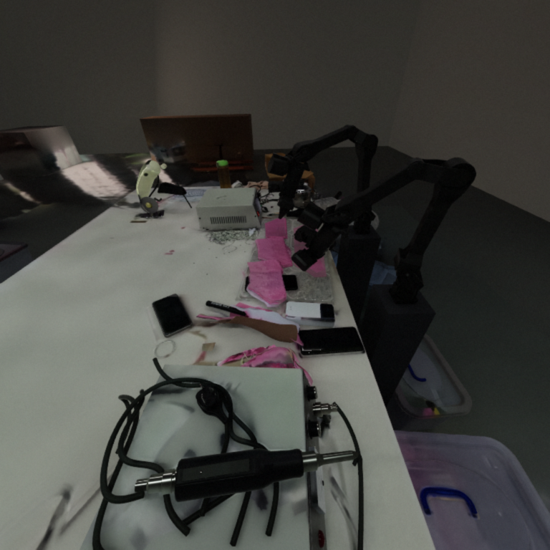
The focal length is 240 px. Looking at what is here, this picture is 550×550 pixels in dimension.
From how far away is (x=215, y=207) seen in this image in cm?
110.3

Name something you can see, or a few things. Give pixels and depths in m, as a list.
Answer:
- translucent tray [308,293]: 0.779 m
- black cable coil [215,396]: 0.380 m
- ultrasonic machine [216,209]: 1.109 m
- black touchscreen gadget [331,339]: 0.633 m

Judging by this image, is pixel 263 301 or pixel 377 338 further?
pixel 377 338

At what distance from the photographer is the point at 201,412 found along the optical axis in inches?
15.25

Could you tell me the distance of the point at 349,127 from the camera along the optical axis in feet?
2.767

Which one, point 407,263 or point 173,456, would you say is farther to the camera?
point 407,263

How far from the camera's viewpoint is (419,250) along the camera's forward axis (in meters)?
0.649

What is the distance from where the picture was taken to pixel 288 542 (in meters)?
0.274

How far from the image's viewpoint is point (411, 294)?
72.6 cm

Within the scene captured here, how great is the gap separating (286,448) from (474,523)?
778mm

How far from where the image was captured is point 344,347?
61.3 centimetres

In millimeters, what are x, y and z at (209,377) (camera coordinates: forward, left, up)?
(435, 117, -183)

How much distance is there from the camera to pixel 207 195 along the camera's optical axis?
1.225m

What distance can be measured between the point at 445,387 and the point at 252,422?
105.1cm

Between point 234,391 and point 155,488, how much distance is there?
156 millimetres

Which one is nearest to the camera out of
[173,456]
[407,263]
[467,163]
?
[173,456]

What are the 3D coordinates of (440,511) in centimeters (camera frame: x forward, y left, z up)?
(69.9, -47.6, -68.2)

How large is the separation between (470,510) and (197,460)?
894mm
